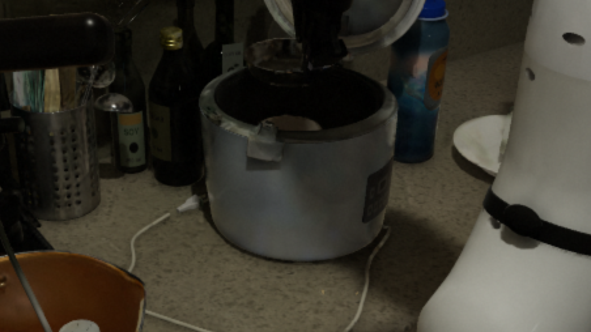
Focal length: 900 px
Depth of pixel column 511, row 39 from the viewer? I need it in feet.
It's about 6.7 ft away.

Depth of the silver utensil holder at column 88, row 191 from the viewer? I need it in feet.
It's about 4.4 ft away.

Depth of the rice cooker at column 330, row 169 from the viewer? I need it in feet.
It's about 3.8 ft away.

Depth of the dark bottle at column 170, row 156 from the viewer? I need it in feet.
It's about 4.6 ft away.

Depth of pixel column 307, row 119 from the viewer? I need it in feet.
It's about 4.5 ft away.

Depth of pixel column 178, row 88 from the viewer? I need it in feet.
It's about 4.4 ft away.

